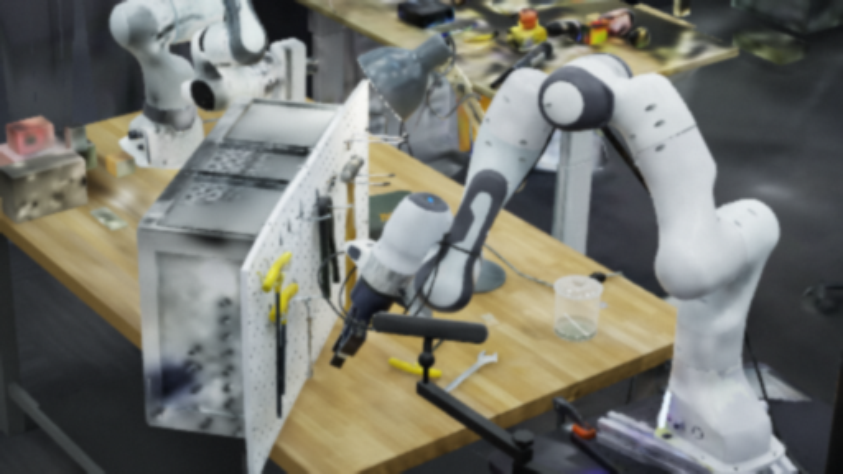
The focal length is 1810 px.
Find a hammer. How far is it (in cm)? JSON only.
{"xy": [354, 168], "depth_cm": 331.2}
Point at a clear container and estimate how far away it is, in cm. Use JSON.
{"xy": [575, 321], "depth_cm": 342.6}
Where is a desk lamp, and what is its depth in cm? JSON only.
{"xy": [409, 78], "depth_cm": 343.1}
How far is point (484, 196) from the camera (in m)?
2.93
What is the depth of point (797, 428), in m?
3.12
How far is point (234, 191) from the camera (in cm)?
312.6
